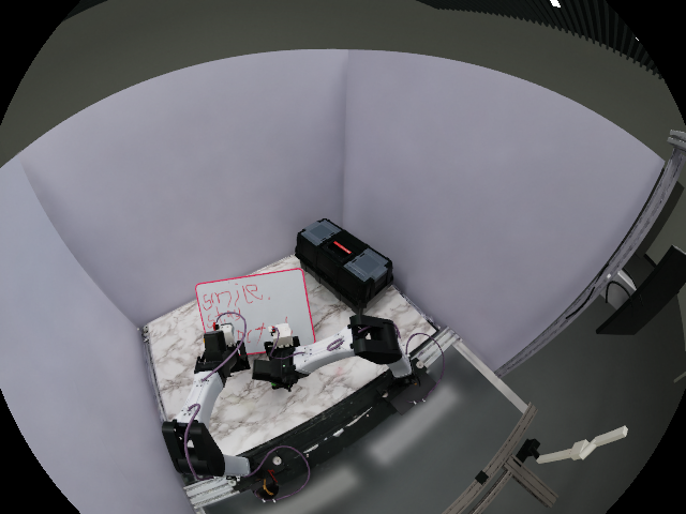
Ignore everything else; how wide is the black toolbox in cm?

Around 26cm across.

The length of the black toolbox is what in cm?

close to 44cm

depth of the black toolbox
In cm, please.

It's 93cm away.

